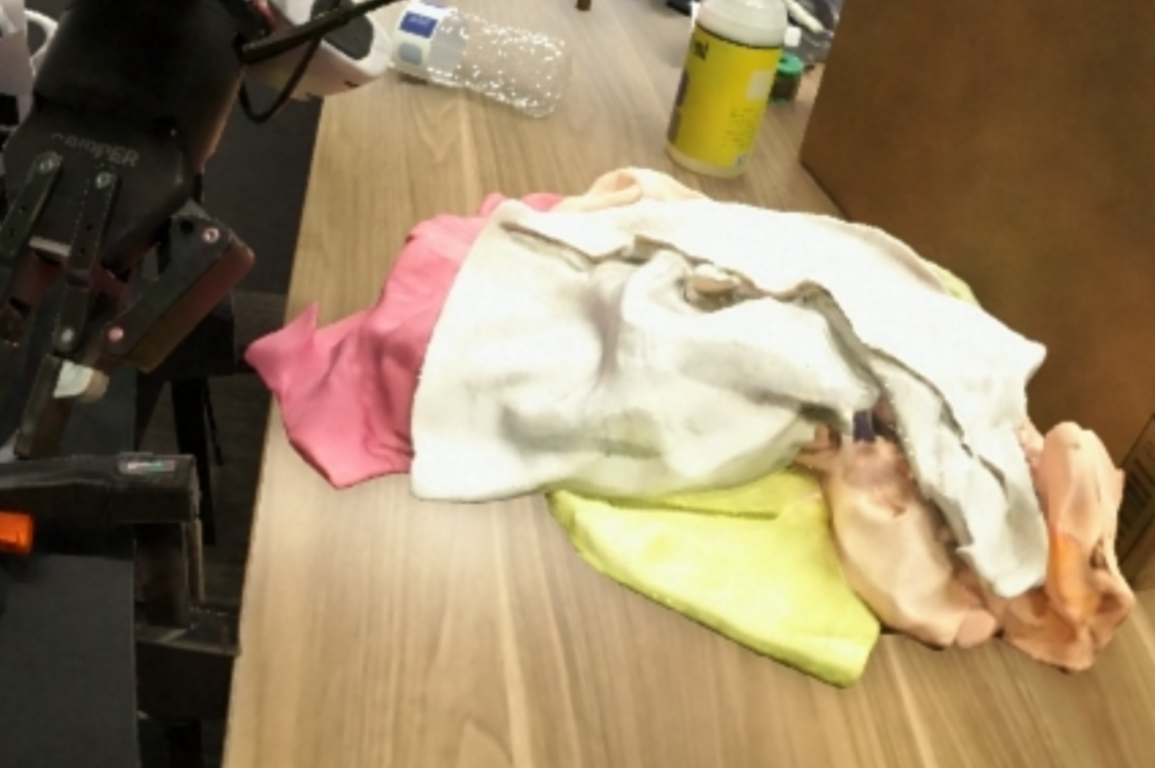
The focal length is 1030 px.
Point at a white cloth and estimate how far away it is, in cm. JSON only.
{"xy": [630, 355], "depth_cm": 42.0}
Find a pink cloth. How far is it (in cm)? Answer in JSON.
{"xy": [350, 371], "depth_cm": 48.1}
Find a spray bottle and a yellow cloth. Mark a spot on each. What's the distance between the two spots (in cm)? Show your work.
Spray bottle: at (720, 126), depth ≈ 72.1 cm
Yellow cloth: at (745, 578), depth ≈ 42.6 cm
Offset in the image plane ≈ 26.4 cm
Depth offset = 72.1 - 42.6 = 29.5 cm
Total distance = √(offset in the image plane² + depth offset²) = √(26.4² + 29.5²) = 39.6 cm
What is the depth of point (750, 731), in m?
0.374
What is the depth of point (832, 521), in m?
0.430
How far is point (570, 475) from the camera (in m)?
0.435
